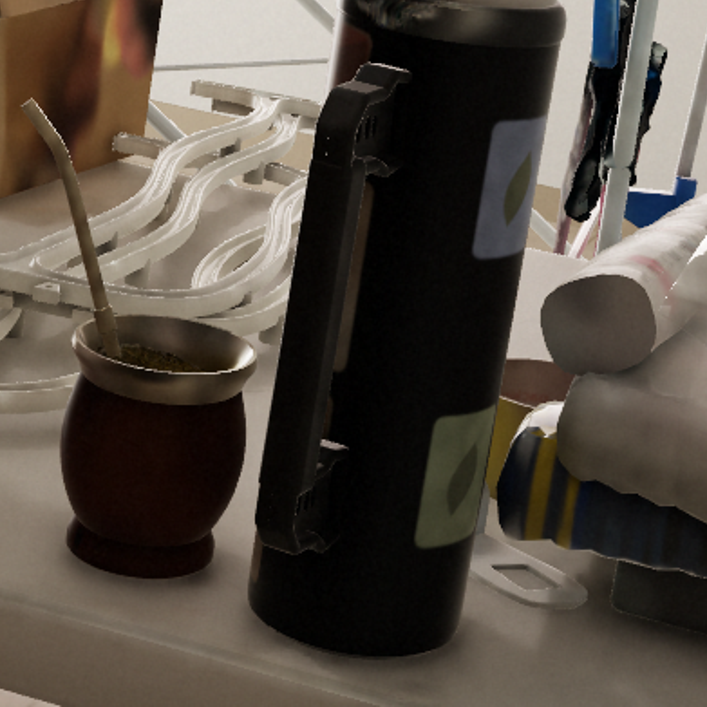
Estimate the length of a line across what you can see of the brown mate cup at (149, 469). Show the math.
Actual size ~ 11.7 cm
Edge pixels: (136, 578), (169, 316)
Apparent size = sqrt((169 - 136)**2 + (578 - 316)**2) = 264 px
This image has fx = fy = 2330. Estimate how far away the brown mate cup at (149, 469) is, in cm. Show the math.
Distance from the camera = focal length * actual size / apparent size = 2330 * 11.7 / 264 = 103.3 cm
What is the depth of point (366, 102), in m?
0.854
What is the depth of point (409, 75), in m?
0.888
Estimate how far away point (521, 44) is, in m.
0.893
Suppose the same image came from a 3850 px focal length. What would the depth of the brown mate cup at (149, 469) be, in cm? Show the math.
Distance from the camera = focal length * actual size / apparent size = 3850 * 11.7 / 264 = 170.6 cm
